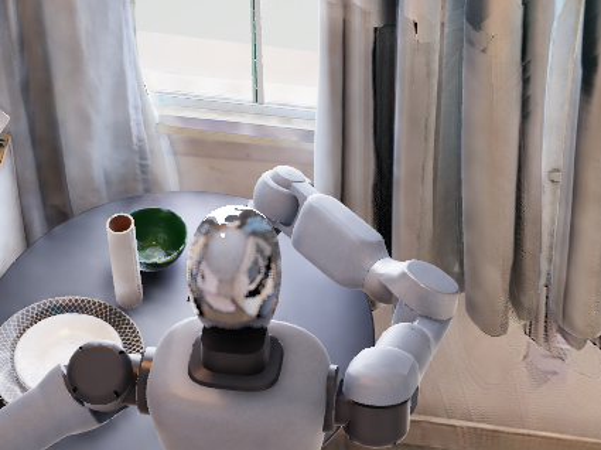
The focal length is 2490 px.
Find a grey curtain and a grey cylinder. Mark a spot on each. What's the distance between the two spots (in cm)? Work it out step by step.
Grey curtain: at (498, 183), depth ~ 438.7 cm
Grey cylinder: at (119, 225), depth ~ 435.5 cm
Gap in the image plane ~ 66.8 cm
Depth gap = 438.7 - 435.5 = 3.2 cm
Distance = sqrt(gap in the image plane**2 + depth gap**2) = sqrt(66.8**2 + 3.2**2) = 66.9 cm
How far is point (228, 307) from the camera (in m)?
3.52
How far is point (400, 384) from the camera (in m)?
3.71
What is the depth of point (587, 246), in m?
4.50
